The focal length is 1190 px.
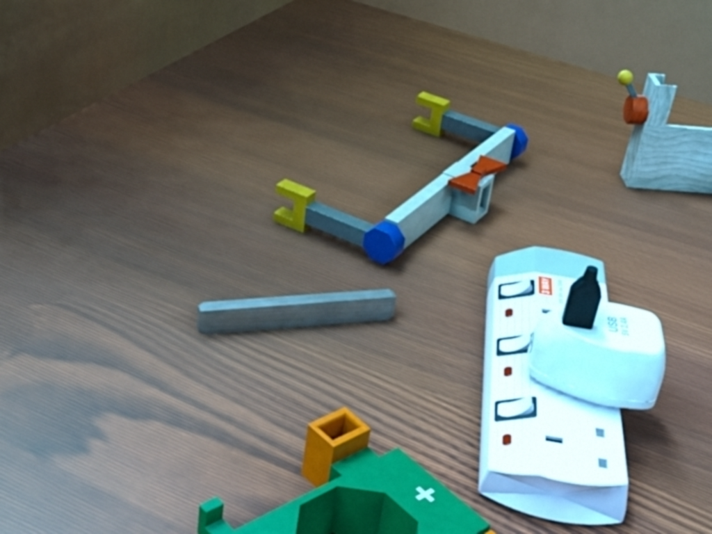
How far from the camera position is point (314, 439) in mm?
526

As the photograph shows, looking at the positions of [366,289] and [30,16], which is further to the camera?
[30,16]

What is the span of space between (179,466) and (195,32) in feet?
1.599

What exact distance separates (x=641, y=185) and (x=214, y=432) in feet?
1.351

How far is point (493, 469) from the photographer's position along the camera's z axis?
0.554 metres

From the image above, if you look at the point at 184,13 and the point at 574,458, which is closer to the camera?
the point at 574,458

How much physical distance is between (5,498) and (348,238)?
277 millimetres

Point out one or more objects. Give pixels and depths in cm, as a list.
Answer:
- white charger plug adapter (624, 369): 57.8 cm

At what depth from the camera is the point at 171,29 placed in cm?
91.9

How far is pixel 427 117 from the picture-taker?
2.993ft

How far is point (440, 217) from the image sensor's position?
30.58 inches

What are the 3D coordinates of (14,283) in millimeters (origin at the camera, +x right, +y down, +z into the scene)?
(-189, 9, 662)

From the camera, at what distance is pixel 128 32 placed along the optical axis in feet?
2.848

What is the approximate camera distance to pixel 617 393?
0.585 meters

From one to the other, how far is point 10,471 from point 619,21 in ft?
2.202

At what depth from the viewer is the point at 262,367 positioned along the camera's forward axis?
0.626 m

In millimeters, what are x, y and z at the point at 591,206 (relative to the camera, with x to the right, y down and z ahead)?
(163, -42, 824)

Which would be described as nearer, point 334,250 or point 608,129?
point 334,250
